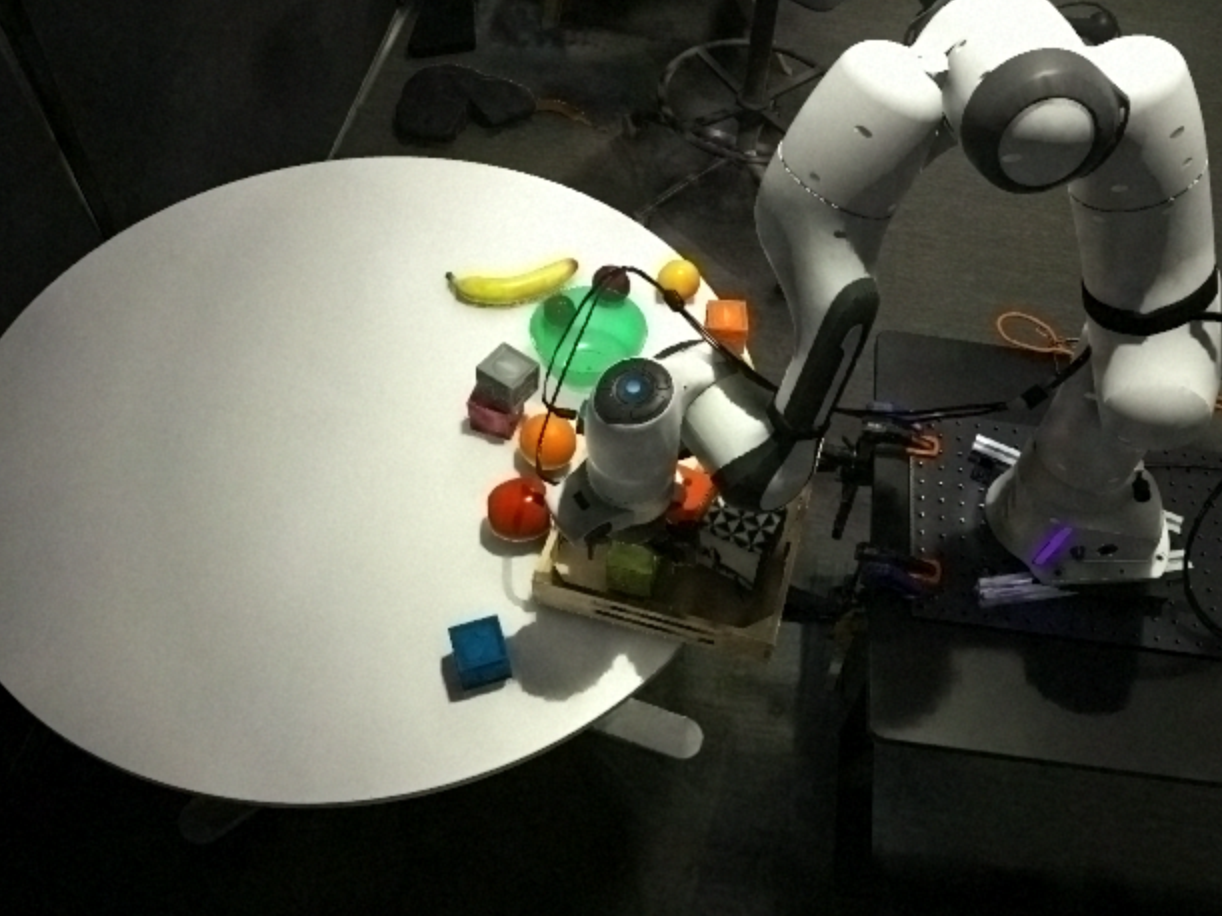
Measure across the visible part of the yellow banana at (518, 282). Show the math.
True size ≈ 15.9 cm
Endpoints: (458, 290), (571, 276)
Size in pixels = √((571 - 458)² + (290 - 276)²) = 114 px
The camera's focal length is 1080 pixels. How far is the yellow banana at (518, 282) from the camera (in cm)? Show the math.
Depth = focal length · true size / size in pixels = 1080 · 15.9 / 114 = 150.6 cm
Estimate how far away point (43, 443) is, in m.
1.314
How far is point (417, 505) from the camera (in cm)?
131.6
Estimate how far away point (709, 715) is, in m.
1.980
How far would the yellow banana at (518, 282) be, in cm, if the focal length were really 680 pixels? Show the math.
Depth = focal length · true size / size in pixels = 680 · 15.9 / 114 = 94.8 cm
